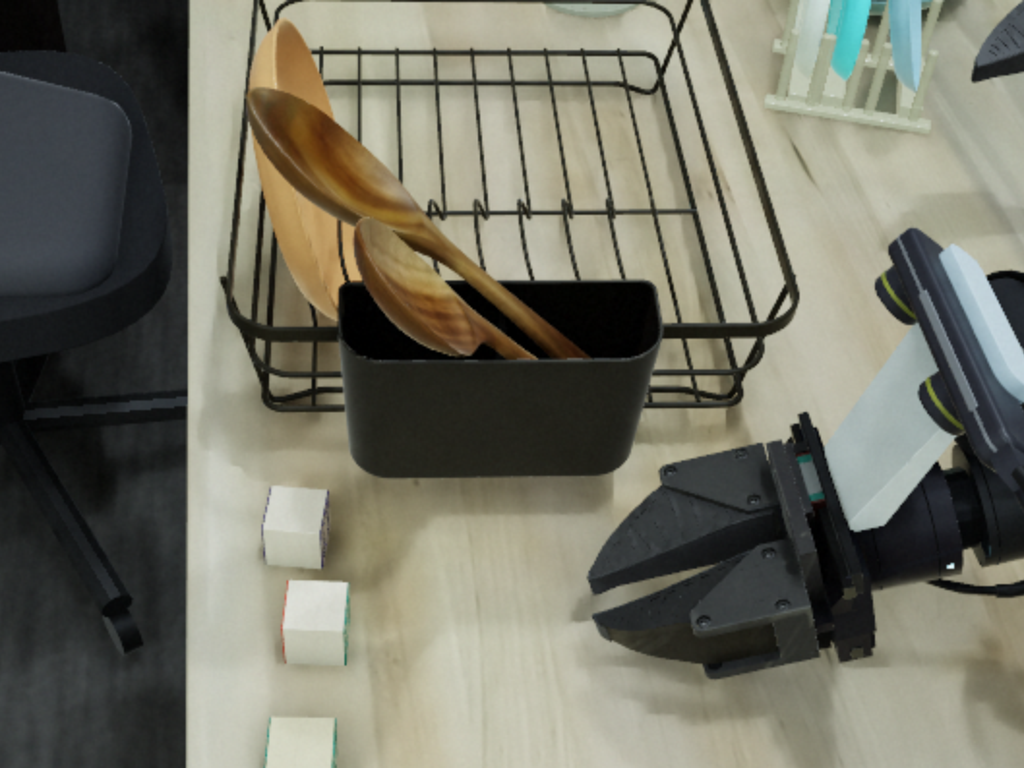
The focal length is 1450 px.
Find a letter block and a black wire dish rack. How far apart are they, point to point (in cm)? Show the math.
Letter block: pixel (304, 610), depth ≈ 68.7 cm
Black wire dish rack: pixel (761, 331), depth ≈ 73.6 cm
Gap in the image plane ≈ 26.5 cm
Depth gap = 73.6 − 68.7 = 4.9 cm
Distance = √(gap in the image plane² + depth gap²) = √(26.5² + 4.9²) = 26.9 cm
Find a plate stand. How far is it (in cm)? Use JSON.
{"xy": [802, 91], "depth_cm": 103.4}
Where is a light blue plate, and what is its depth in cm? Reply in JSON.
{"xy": [899, 12], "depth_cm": 96.2}
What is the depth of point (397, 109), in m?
0.982
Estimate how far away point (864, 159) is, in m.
1.000
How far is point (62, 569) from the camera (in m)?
1.798
